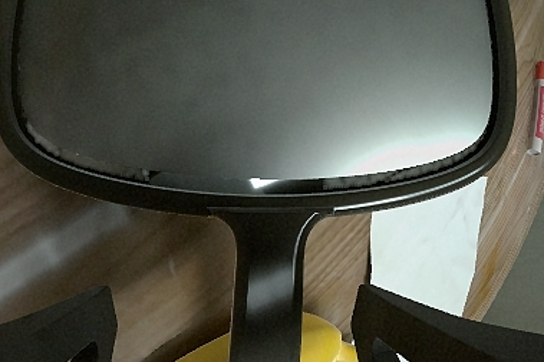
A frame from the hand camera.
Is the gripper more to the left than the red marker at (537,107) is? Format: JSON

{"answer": true}

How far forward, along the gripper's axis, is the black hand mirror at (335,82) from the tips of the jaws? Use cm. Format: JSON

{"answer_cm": 3.2}

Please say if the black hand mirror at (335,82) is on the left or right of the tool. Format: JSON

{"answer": "right"}

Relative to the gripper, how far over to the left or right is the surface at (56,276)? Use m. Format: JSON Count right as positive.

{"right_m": -0.065}

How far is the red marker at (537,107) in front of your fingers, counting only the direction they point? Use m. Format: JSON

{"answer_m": 0.221}

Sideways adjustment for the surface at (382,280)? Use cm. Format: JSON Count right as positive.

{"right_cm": 8.7}

